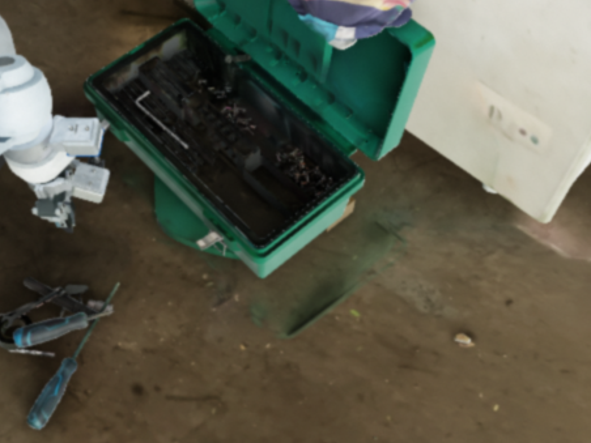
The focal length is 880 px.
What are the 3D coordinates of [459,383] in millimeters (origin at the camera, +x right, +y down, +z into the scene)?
(244, 242, 1321)

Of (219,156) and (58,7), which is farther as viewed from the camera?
(58,7)

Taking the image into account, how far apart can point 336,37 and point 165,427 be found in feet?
2.037

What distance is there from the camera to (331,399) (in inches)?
51.77

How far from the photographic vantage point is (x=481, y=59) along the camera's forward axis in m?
1.271

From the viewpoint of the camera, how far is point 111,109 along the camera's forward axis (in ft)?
4.717

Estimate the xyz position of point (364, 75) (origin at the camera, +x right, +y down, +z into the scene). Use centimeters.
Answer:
(10.5, -22.5, 135.3)

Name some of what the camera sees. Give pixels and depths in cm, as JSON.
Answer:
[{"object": "short blue-grey screwdriver", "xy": [35, 329], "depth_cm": 131.0}, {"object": "long blue-grey screwdriver", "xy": [62, 379], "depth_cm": 129.2}, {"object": "black tool tray", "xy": [280, 169], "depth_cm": 143.2}]

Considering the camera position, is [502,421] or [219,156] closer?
[502,421]

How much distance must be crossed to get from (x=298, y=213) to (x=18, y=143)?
1.526 feet

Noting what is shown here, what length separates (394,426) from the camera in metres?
1.281

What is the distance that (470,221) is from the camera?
1.524 m

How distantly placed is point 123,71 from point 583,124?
0.752 metres

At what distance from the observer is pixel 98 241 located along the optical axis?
57.90 inches

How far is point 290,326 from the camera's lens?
1.399 meters

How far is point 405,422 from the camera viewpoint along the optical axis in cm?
128.4

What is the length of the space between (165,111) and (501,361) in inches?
26.75

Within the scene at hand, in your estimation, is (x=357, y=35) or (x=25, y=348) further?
(x=25, y=348)
